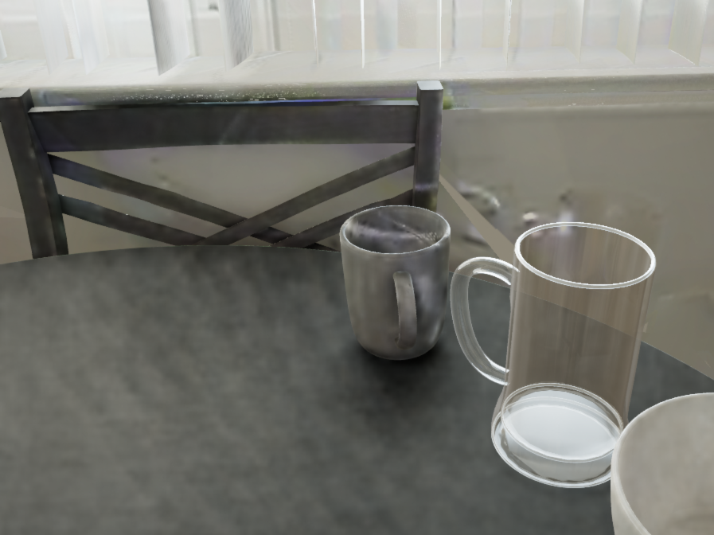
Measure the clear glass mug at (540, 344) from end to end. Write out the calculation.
Physical span ~ 17.2 cm
Endpoints: (518, 472), (563, 222)
Span in the image = sqrt((563 - 518)**2 + (472 - 222)**2) = 254 px
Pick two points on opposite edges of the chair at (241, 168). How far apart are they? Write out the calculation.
Physical span ~ 45.1 cm
Endpoints: (14, 173), (440, 165)
Span in the image = sqrt((440 - 14)**2 + (173 - 165)**2) = 426 px
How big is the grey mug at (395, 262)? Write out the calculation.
Physical span ~ 12.9 cm
Endpoints: (395, 205), (395, 359)
Span in the image = 359 - 205 = 154 px
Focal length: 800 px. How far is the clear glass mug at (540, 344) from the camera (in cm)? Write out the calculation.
Distance from the camera = focal length * physical span / span in the image = 800 * 17.2 / 254 = 54.2 cm
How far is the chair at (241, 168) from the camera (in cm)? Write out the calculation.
Distance from the camera = focal length * physical span / span in the image = 800 * 45.1 / 426 = 84.7 cm
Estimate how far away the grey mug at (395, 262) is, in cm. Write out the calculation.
Distance from the camera = focal length * physical span / span in the image = 800 * 12.9 / 154 = 67.0 cm
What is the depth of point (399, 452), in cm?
57.0
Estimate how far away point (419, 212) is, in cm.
67.3
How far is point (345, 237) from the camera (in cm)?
62.9
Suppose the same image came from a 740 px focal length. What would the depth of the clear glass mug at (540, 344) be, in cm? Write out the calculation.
Distance from the camera = focal length * physical span / span in the image = 740 * 17.2 / 254 = 50.1 cm
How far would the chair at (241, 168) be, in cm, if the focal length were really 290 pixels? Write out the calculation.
Distance from the camera = focal length * physical span / span in the image = 290 * 45.1 / 426 = 30.7 cm
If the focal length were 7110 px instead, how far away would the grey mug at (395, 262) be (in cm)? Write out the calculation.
Distance from the camera = focal length * physical span / span in the image = 7110 * 12.9 / 154 = 595.6 cm
